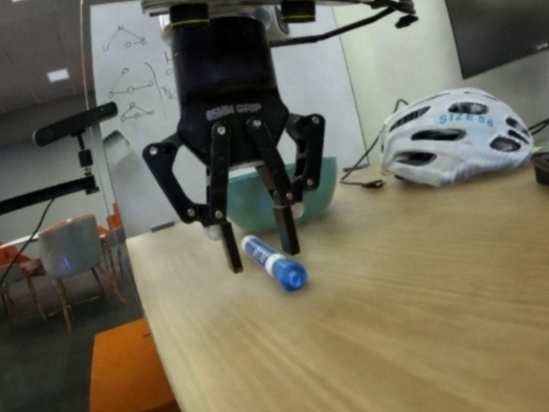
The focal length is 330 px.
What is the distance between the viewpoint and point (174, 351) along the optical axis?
0.515 feet

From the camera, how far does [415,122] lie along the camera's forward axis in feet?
1.276

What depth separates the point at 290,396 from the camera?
10.6cm

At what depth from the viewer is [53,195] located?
1.553ft

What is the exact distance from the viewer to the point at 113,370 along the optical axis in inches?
20.81

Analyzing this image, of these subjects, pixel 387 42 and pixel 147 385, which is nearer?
pixel 147 385

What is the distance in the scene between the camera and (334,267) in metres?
0.222

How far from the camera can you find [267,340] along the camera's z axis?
151 millimetres

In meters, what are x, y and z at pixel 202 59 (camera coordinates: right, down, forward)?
(-0.049, -0.093, 0.192)

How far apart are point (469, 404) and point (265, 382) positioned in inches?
3.04

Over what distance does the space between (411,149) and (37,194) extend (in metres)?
0.589

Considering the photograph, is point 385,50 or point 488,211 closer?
point 488,211

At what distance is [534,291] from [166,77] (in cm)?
75.7

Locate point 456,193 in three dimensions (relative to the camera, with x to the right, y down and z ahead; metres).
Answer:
(0.206, -0.013, 0.329)

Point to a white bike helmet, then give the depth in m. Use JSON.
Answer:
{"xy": [408, 138], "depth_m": 0.399}

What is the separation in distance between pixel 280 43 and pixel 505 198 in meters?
0.251

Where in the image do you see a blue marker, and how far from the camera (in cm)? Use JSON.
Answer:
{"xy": [263, 252], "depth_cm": 24.5}

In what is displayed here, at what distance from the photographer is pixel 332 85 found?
0.900 m

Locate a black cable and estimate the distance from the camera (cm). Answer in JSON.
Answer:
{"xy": [532, 156], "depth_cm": 35.5}

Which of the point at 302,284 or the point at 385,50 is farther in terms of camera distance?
the point at 385,50
